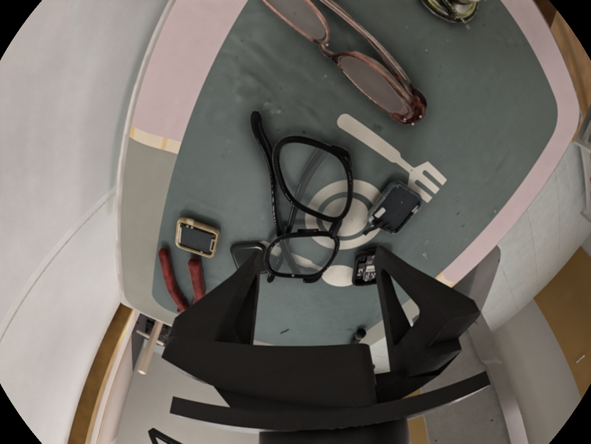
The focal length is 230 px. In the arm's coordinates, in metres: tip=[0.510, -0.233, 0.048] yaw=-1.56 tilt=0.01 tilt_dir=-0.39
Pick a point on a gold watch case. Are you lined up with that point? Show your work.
Gold watch case: at (188, 239)
Spot straight below the gripper: (313, 215)
Error right in the picture ~ -0.115 m
Error up in the picture ~ -0.030 m
Picture right, in the arm's axes = (cos(yaw), sin(yaw)) = (cos(-1.56), sin(-1.56)) = (0.011, -1.000)
Picture up, in the arm's axes = (-sin(yaw), cos(yaw)) = (1.000, 0.011)
Move = error right * picture right + error up * picture up = -0.115 * (0.011, -1.000) + (-0.030) * (1.000, 0.011) = (-0.031, 0.115) m
Goal = tip + move = (0.510, -0.233) + (-0.031, 0.115) = (0.479, -0.118) m
Distance to move = sqrt((-0.031)**2 + 0.115**2) = 0.119 m
Lined up (within 0.02 m)? 0.119 >= 0.02, so no
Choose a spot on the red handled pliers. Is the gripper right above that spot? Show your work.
Red handled pliers: at (164, 257)
Spot straight below the gripper: (313, 215)
Error right in the picture ~ -0.149 m
Error up in the picture ~ -0.050 m
Picture right, in the arm's axes = (cos(yaw), sin(yaw)) = (cos(-1.56), sin(-1.56)) = (0.011, -1.000)
Picture up, in the arm's axes = (-sin(yaw), cos(yaw)) = (1.000, 0.011)
Move = error right * picture right + error up * picture up = -0.149 * (0.011, -1.000) + (-0.050) * (1.000, 0.011) = (-0.052, 0.148) m
Goal = tip + move = (0.510, -0.233) + (-0.052, 0.148) = (0.458, -0.085) m
Distance to move = sqrt((-0.052)**2 + 0.148**2) = 0.157 m
Lined up (within 0.02 m)? 0.157 >= 0.02, so no
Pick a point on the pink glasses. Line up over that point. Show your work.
Pink glasses: at (392, 92)
Spot straight below the gripper: (313, 215)
Error right in the picture ~ 0.043 m
Error up in the picture ~ 0.098 m
Picture right, in the arm's axes = (cos(yaw), sin(yaw)) = (cos(-1.56), sin(-1.56)) = (0.011, -1.000)
Picture up, in the arm's axes = (-sin(yaw), cos(yaw)) = (1.000, 0.011)
Move = error right * picture right + error up * picture up = 0.043 * (0.011, -1.000) + 0.098 * (1.000, 0.011) = (0.098, -0.042) m
Goal = tip + move = (0.510, -0.233) + (0.098, -0.042) = (0.608, -0.275) m
Distance to move = sqrt(0.098**2 + (-0.042)**2) = 0.107 m
Lined up before moving (within 0.02 m)? 0.107 >= 0.02, so no
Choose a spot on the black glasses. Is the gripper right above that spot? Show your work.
Black glasses: at (311, 163)
Spot straight below the gripper: (313, 215)
Error right in the picture ~ -0.003 m
Error up in the picture ~ 0.042 m
Picture right, in the arm's axes = (cos(yaw), sin(yaw)) = (cos(-1.56), sin(-1.56)) = (0.011, -1.000)
Picture up, in the arm's axes = (-sin(yaw), cos(yaw)) = (1.000, 0.011)
Move = error right * picture right + error up * picture up = -0.003 * (0.011, -1.000) + 0.042 * (1.000, 0.011) = (0.042, 0.003) m
Goal = tip + move = (0.510, -0.233) + (0.042, 0.003) = (0.552, -0.230) m
Distance to move = sqrt(0.042**2 + 0.003**2) = 0.042 m
Lined up (within 0.02 m)? 0.042 >= 0.02, so no
